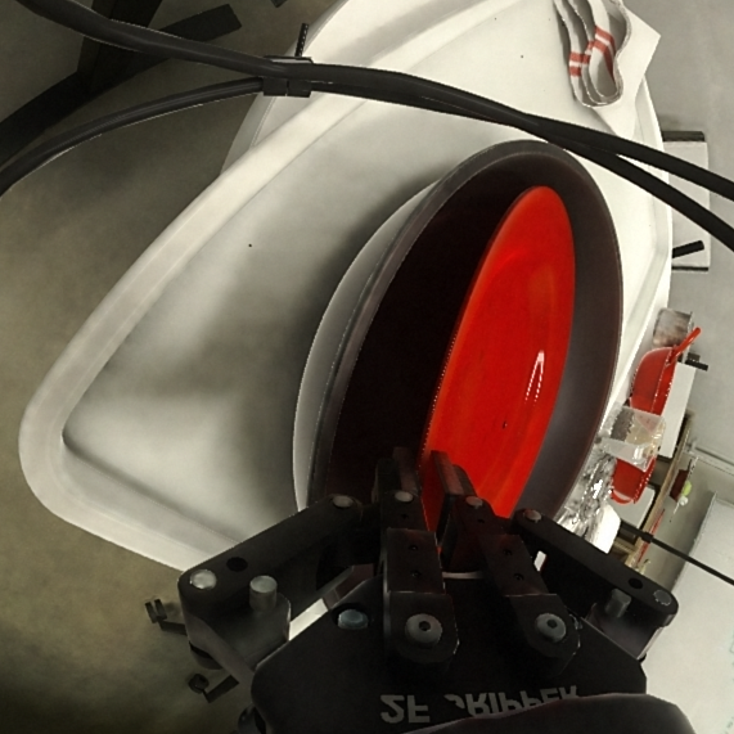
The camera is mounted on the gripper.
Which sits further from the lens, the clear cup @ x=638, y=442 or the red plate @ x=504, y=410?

I'd go with the clear cup.

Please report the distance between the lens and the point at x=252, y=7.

Roughly 702 millimetres.

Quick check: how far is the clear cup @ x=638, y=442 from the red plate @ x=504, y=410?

Around 337 millimetres, point to point.

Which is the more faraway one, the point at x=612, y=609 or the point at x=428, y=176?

It would be the point at x=428, y=176.

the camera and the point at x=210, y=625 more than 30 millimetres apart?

Yes

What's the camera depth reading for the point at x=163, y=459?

Somewhere near 155 millimetres.

